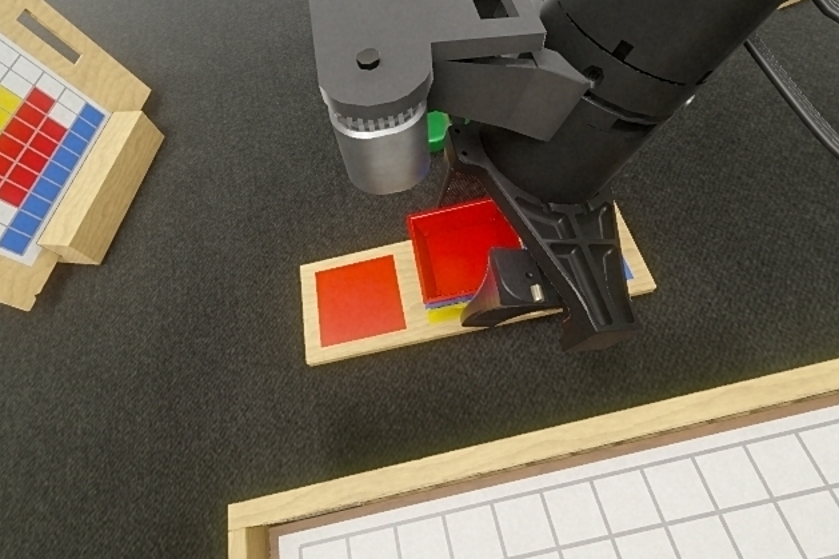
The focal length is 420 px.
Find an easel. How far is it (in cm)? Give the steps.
Location: (118, 168)
Edge pixels: (62, 262), (147, 117)
Size in pixels = sqrt((147 - 62)^2 + (262 - 117)^2) = 168 px
True size: about 13.5 cm
Depth = focal length * true size / size in pixels = 420 * 13.5 / 168 = 33.8 cm
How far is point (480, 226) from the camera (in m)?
0.257
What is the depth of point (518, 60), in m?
0.118
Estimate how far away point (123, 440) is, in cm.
26.2
